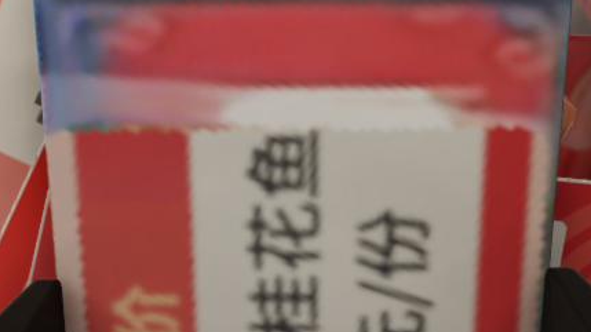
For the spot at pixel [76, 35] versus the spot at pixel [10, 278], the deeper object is the spot at pixel [10, 278].
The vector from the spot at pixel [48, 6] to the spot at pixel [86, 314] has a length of 4 centimetres.
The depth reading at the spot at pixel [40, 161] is 12 centimetres.
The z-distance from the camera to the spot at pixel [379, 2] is 10 centimetres.
